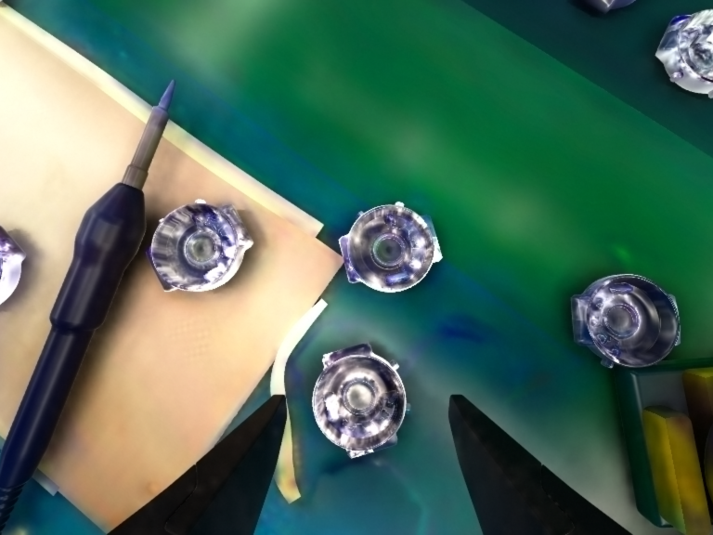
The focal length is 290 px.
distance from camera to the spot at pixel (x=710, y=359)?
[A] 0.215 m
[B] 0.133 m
B
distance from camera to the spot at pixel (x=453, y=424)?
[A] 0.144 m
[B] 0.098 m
B
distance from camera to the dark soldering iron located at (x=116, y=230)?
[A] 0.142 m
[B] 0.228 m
A
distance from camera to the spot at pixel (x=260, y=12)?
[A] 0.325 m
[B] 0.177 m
B
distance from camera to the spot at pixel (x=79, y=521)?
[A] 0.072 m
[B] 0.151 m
B
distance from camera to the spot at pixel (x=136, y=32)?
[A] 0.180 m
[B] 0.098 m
A
